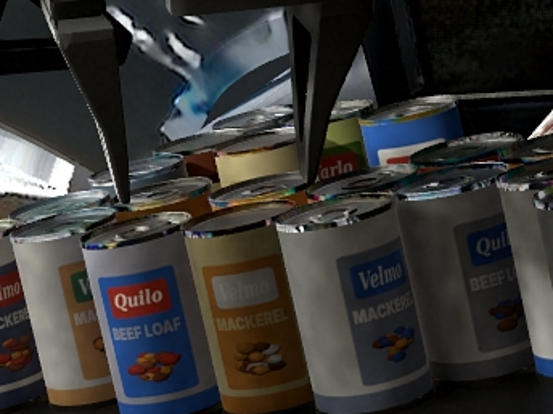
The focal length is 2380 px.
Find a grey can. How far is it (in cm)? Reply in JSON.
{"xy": [351, 265], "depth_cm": 100.7}
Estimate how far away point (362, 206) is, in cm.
103.7
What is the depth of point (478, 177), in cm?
104.1
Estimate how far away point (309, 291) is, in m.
1.017
